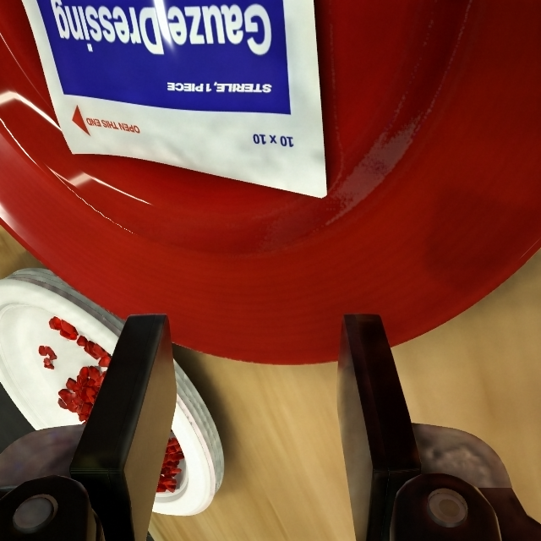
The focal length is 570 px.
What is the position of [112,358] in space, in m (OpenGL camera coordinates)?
(-0.025, -0.014, -0.092)

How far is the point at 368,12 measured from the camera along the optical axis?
133 millimetres

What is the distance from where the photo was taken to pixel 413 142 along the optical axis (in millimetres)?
131

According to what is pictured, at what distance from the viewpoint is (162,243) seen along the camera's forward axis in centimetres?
20.2

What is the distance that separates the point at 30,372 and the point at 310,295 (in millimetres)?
226

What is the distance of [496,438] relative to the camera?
0.186m

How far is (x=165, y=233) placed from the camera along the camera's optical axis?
7.98 inches

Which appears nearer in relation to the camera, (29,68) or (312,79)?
(312,79)

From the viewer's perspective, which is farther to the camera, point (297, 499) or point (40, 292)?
point (297, 499)

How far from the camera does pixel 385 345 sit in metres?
0.095

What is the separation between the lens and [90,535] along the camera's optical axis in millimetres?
65

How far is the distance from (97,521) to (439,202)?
0.096m

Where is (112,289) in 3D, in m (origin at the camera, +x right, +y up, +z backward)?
(-0.060, -0.007, -0.218)

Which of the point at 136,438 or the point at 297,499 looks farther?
the point at 297,499

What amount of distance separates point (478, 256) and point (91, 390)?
0.218m

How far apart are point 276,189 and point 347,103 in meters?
0.038

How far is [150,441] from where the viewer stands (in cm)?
9.0

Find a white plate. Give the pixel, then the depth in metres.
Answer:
(204, 420), 0.251 metres
